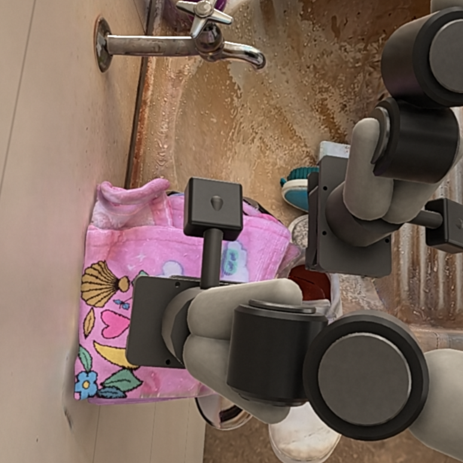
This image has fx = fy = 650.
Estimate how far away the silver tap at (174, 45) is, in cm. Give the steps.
True size: about 14.1 cm
Endpoints: (95, 45), (246, 45)
Apparent size = 246 - 95 = 151 px
Distance from the camera = focal length * true size / apparent size = 650 * 14.1 / 151 = 60.7 cm
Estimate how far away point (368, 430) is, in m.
0.329
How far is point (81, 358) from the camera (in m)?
0.574
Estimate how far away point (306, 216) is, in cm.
95.9
